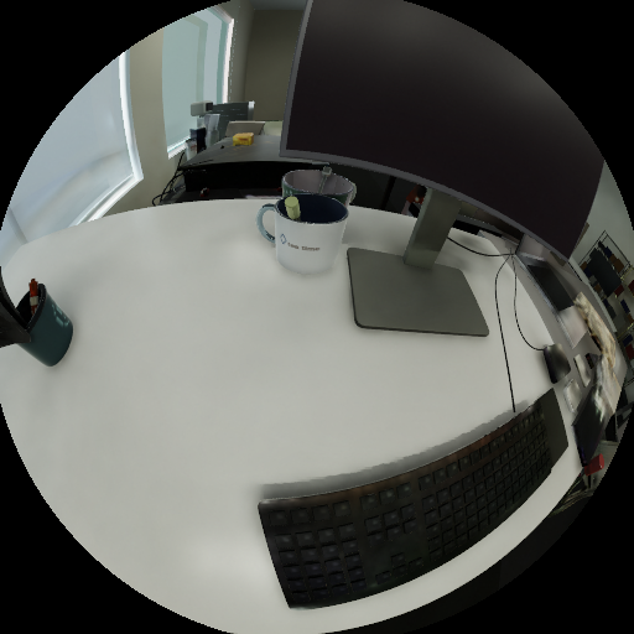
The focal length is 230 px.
> What depth would a depth sensor at the camera report for the black keyboard at x=453, y=487? (Unit: cm) Just the number.
16.5
> between the dark teal mug at x=62, y=342 and point x=523, y=185 which is further from camera
dark teal mug at x=62, y=342
> Estimate how far the white mug at x=292, y=238 lies from the dark teal mug at x=62, y=342 in the physical scene. (Unit: cm) Just the number.
39.5
> Tell me the distance from the viewpoint to the white mug at x=292, y=238. (Unit: cm) Just the number.
28.9
> How far does point x=118, y=406 lie from the point of view of this shot? (Unit: cm) Just the number.
18.3
